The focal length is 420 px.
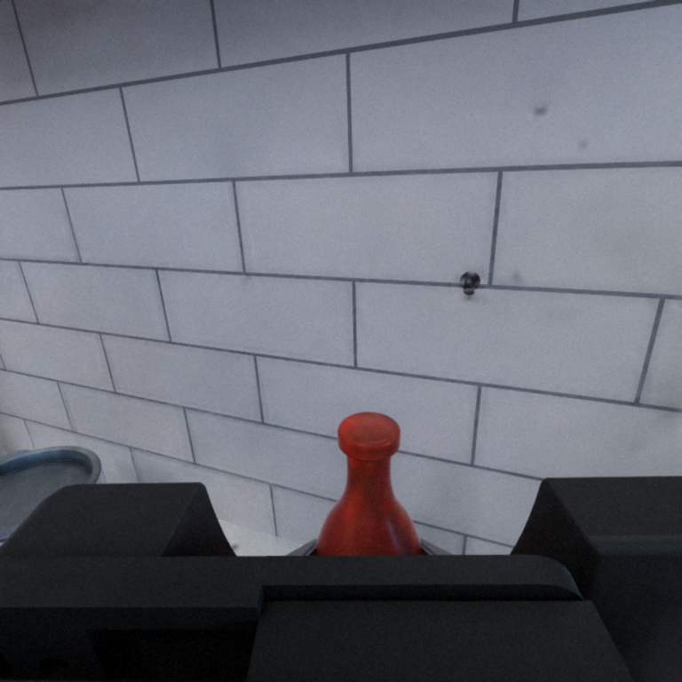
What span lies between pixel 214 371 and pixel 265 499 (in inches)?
2.93

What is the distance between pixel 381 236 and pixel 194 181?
3.18 inches

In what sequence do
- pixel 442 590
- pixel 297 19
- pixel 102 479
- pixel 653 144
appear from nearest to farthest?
1. pixel 442 590
2. pixel 653 144
3. pixel 297 19
4. pixel 102 479

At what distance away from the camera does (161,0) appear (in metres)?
0.15

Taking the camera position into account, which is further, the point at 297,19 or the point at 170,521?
the point at 297,19

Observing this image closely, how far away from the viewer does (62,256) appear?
21.4 centimetres

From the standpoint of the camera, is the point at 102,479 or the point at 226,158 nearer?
the point at 226,158

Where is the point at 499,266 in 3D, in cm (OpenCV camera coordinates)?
(5.2, -2.4, 13.8)

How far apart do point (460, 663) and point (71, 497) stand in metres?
0.04

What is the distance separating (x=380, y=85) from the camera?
132mm

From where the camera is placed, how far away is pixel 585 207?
0.12 metres

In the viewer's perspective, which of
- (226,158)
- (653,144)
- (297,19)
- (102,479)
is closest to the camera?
(653,144)

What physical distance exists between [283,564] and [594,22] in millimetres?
142

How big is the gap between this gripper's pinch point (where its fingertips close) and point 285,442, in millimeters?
67

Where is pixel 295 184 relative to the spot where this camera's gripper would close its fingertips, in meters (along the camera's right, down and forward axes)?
(-0.025, -0.132, 0.003)

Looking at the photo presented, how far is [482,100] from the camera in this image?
0.12 meters

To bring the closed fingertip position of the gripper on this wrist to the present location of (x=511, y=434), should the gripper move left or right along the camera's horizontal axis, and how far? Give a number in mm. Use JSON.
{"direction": "right", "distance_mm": 55}

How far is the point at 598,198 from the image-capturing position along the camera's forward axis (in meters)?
0.12

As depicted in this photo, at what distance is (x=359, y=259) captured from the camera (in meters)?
0.15

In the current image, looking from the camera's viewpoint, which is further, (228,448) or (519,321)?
(228,448)

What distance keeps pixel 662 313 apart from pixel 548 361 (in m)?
0.03

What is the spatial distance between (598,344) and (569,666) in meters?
0.12

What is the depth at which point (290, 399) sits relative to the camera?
0.626 feet

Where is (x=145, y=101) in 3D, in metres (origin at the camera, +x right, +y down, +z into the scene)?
(-0.077, -0.094, 0.165)

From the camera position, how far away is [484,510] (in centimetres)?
17.3

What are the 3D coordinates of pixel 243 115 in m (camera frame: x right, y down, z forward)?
(-0.035, -0.081, 0.152)

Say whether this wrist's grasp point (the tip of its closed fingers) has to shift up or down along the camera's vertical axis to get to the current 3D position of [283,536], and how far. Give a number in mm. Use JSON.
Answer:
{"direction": "down", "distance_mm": 31}
